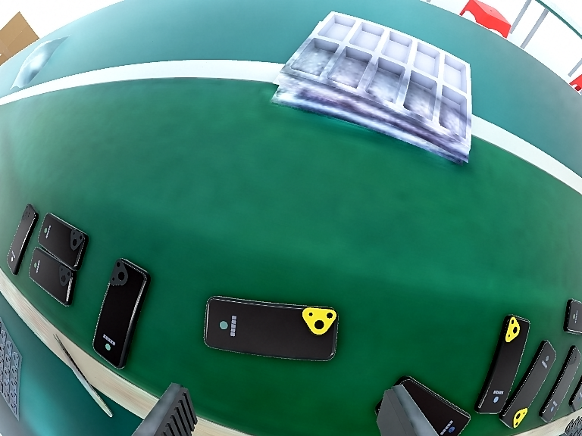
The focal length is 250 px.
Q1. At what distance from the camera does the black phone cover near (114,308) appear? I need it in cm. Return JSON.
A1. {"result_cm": 19.9}

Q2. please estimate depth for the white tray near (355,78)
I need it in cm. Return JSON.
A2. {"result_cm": 25.6}

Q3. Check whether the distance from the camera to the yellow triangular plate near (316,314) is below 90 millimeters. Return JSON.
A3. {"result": false}

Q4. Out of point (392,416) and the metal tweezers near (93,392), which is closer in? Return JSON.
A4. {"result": "point (392,416)"}

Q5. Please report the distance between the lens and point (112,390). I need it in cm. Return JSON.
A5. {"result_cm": 17.7}

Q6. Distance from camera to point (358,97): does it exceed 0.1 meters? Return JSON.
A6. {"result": true}

